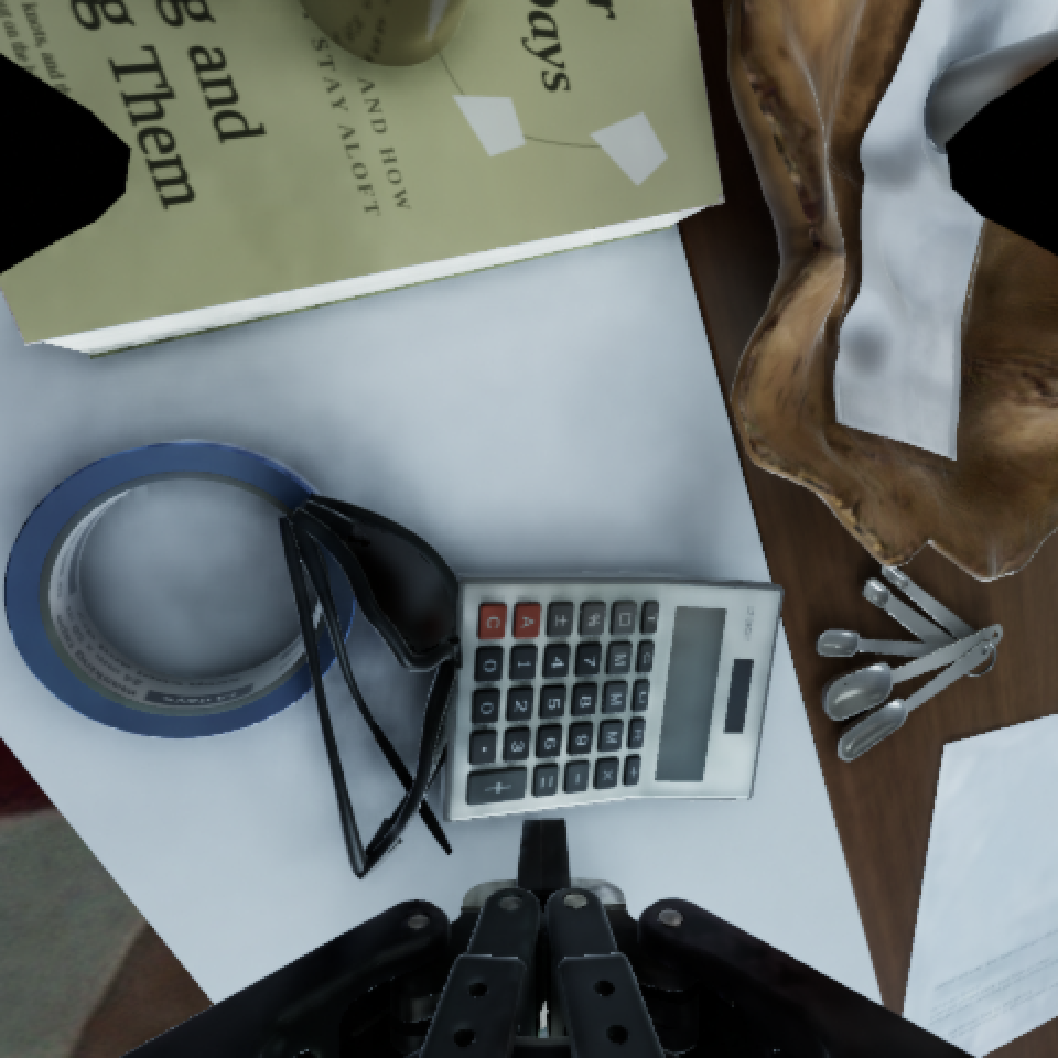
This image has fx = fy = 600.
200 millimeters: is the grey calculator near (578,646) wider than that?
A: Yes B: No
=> B
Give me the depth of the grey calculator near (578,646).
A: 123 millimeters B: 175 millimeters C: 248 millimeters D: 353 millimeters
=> C
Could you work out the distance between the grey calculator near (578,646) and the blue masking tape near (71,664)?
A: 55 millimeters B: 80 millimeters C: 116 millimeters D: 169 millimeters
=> D
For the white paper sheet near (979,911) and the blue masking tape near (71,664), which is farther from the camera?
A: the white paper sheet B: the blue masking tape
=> A
